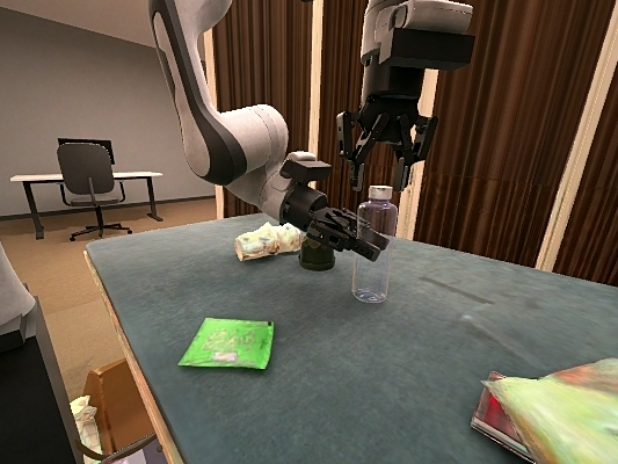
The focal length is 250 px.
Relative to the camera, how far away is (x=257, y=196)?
44.2 cm

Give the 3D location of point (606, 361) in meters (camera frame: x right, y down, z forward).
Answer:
(0.279, 0.123, 0.269)

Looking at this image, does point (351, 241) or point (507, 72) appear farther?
point (507, 72)

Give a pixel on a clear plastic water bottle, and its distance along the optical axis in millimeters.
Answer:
(372,276), 390 millimeters

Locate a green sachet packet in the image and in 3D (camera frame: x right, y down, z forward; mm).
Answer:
(245, 347), at (-81, 141, 303)

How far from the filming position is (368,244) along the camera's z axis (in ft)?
1.242

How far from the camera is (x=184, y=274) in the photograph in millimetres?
494

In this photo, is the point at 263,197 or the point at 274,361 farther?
the point at 263,197

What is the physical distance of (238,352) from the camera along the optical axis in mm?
295

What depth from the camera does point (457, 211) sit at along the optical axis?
1010mm

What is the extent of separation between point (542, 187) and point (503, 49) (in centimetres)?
47.3

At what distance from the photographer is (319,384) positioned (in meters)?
0.266

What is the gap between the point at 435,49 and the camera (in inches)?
10.80

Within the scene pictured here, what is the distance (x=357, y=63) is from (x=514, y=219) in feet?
2.762

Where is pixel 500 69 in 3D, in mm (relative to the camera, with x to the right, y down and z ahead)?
(599, -520, 876)

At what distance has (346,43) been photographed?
108.0 centimetres

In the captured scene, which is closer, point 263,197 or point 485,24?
point 263,197

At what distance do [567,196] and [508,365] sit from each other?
938mm

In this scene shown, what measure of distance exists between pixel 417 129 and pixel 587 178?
90.7 cm
